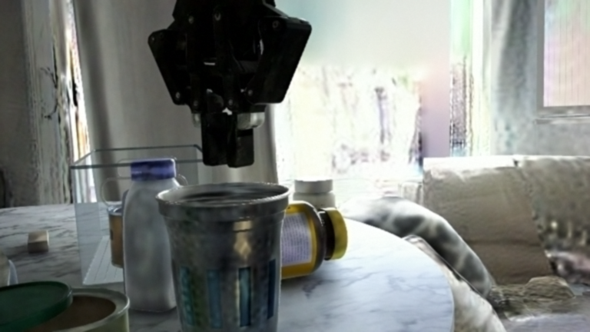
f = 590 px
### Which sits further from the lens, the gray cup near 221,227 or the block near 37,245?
The block is deeper.

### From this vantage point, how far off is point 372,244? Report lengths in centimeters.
Approximately 75.5 cm.

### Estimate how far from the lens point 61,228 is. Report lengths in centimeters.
I'd say 92.2 cm.

